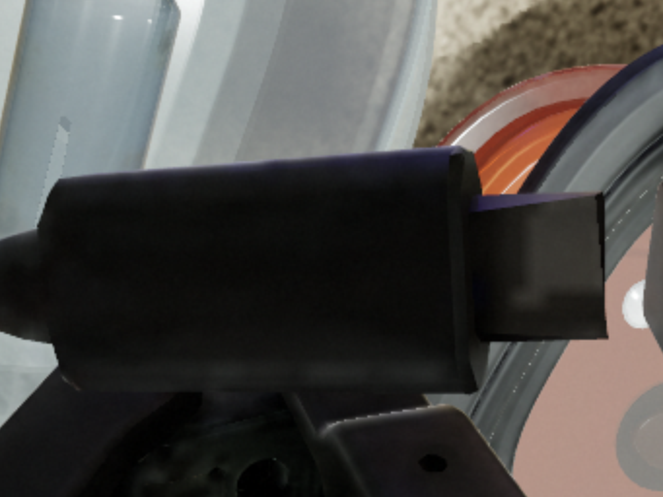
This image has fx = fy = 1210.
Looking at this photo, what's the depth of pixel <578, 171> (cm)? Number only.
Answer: 26.3
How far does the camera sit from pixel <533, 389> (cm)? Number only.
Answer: 28.5
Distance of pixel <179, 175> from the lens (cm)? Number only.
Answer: 7.2
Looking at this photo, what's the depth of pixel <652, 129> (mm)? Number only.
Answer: 263
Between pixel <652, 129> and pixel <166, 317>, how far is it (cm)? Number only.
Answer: 20.9
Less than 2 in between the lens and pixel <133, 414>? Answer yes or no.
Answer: no
